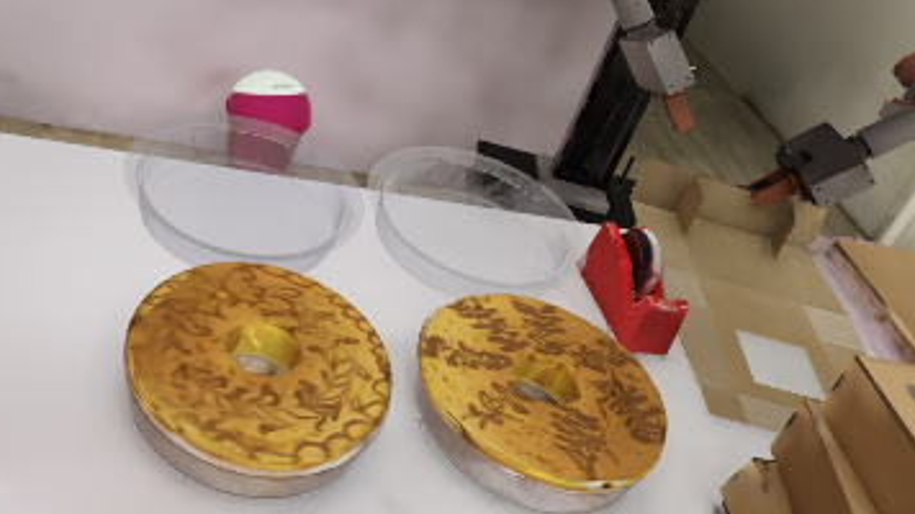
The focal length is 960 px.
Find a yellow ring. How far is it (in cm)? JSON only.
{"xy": [232, 425], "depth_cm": 85.1}
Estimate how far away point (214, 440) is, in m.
0.834
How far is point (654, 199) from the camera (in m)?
1.521
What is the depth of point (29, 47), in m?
2.579
